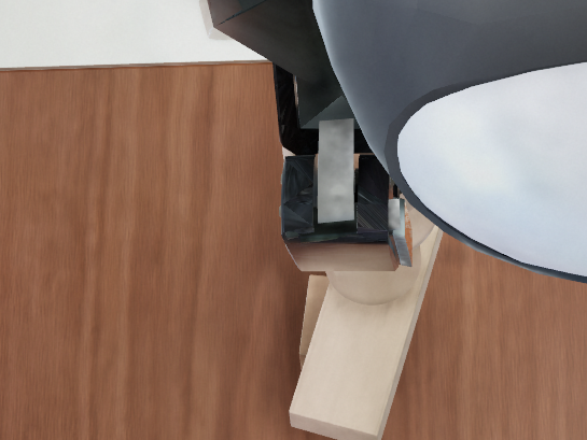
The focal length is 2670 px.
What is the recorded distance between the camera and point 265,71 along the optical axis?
0.943m

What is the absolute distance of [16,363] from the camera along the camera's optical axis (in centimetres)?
90.2

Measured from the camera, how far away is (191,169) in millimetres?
929

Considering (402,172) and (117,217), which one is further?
(117,217)

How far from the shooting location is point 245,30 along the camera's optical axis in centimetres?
64.3

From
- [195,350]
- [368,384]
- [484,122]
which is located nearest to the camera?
[484,122]

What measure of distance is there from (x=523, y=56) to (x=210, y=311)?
489 mm

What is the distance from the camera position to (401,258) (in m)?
0.693

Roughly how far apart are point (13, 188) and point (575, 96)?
0.522 metres

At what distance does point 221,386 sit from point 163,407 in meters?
0.021

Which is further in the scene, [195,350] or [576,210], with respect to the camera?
[195,350]

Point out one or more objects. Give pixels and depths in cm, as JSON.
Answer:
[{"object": "long wooden plank block", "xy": [335, 399], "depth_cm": 84.3}]

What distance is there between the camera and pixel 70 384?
2.944 ft

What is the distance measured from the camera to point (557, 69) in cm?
42.5

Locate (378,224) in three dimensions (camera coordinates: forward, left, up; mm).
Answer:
(652, -21, -1)

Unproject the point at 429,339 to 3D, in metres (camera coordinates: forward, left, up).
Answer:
(0.898, -0.046, -0.040)

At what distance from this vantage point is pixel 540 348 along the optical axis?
35.21 inches

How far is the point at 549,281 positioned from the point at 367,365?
0.089 metres
